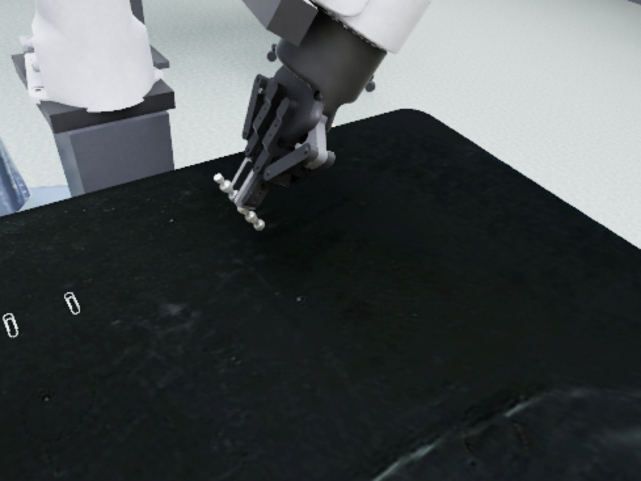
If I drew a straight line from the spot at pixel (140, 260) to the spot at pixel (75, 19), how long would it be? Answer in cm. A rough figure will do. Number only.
32
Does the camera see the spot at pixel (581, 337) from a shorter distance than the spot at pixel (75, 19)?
yes
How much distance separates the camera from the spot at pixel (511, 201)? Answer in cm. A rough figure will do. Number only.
63
